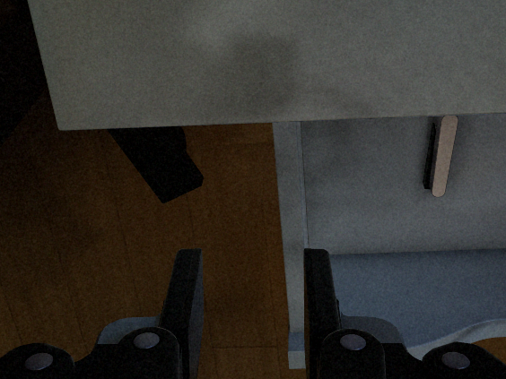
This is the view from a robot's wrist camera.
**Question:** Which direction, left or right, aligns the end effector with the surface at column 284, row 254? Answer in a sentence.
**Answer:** The side of the gripper that the surface at column 284, row 254 is on is the right.

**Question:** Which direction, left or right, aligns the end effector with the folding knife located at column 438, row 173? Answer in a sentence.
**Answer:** The side of the gripper that the folding knife located at column 438, row 173 is on is the right.

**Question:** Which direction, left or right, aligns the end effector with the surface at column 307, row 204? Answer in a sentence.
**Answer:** The side of the gripper that the surface at column 307, row 204 is on is the right.

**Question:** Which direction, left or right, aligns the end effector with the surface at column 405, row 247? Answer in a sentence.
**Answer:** The side of the gripper that the surface at column 405, row 247 is on is the right.

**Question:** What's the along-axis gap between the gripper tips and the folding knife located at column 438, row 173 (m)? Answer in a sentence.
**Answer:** The forward offset of the folding knife located at column 438, row 173 from the gripper's fingertips along the approach axis is 0.254 m.

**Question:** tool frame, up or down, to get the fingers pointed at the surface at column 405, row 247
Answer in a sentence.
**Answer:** For pointing at the surface at column 405, row 247, the required vertical shift in gripper coordinates is down.

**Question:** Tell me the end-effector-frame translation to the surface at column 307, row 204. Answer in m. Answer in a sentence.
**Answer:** The fingertips will meet the surface at column 307, row 204 after a gripper-frame move of 0.031 m to the right, 0.104 m down and 0.281 m forward.

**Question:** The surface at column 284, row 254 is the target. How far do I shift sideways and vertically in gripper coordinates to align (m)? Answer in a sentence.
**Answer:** In the gripper's own frame, pointing the fingers straight at the surface at column 284, row 254 calls for a shift of 0.014 m to the right and 0.102 m down.

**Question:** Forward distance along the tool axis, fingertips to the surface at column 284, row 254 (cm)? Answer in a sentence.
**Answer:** To be level with the surface at column 284, row 254, the gripper must still advance 20.6 cm.

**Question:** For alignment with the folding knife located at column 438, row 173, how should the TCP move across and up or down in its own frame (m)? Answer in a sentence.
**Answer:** The in-plane displacement from the gripper axis to the folding knife located at column 438, row 173 amounts to 0.112 m to the right and 0.071 m down.

